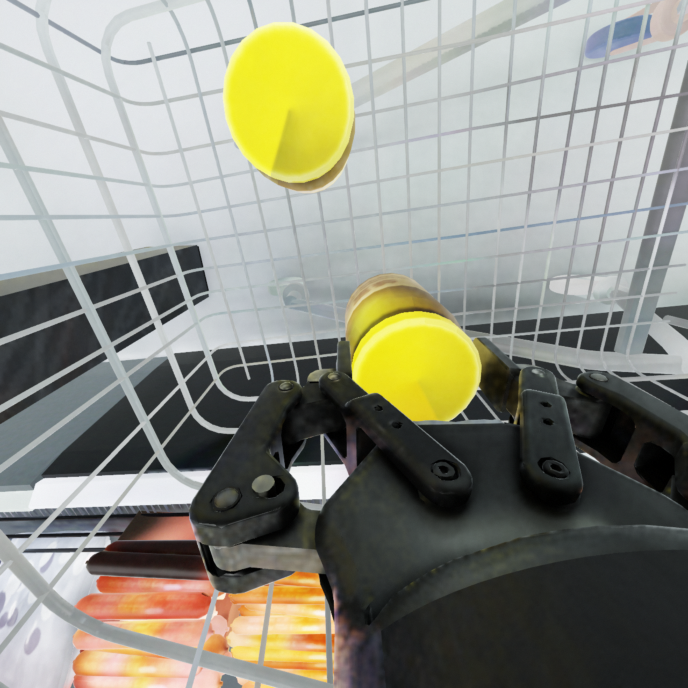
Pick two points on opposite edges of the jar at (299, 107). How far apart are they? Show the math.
Physical size ≈ 6.3 cm
Edges: (224, 107), (354, 107)
Size in the image = 354 − 224 = 130 px
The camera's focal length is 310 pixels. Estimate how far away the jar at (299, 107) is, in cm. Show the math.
Distance from the camera = focal length × physical size / size in the image = 310 × 6.3 / 130 = 15.0 cm
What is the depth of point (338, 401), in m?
0.10
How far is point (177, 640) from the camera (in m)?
0.38
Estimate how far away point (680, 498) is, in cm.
7.6
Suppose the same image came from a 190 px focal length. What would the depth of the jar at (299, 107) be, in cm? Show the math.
Distance from the camera = focal length × physical size / size in the image = 190 × 6.3 / 130 = 9.2 cm
